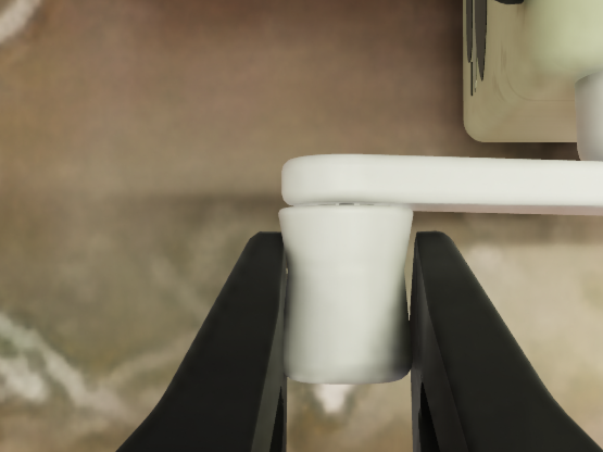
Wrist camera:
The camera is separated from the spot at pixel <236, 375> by 10.0 cm.
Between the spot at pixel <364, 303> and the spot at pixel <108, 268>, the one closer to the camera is the spot at pixel <364, 303>.
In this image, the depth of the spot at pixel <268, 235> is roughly 12.5 cm.
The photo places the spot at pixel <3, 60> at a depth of 20.2 cm.
